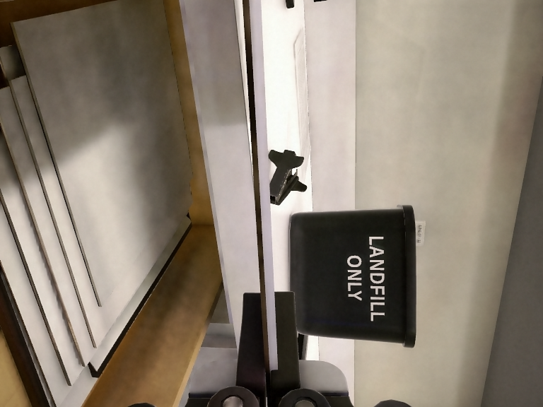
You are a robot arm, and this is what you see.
The camera sees the printed paper sheet at (x=304, y=119) at a depth of 857 millimetres.
The camera sees the spot at (x=340, y=221) at a depth of 619 millimetres.
The camera sees the spot at (x=362, y=392) at a depth of 1385 millimetres.
The camera sees the black staple remover at (x=281, y=184) at a depth of 462 millimetres.
The camera sees the black landfill bin at (x=356, y=283) at a depth of 609 millimetres.
The camera sees the spot at (x=514, y=373) at a depth of 1070 millimetres.
The spot at (x=374, y=191) appears at a camera distance of 1074 millimetres.
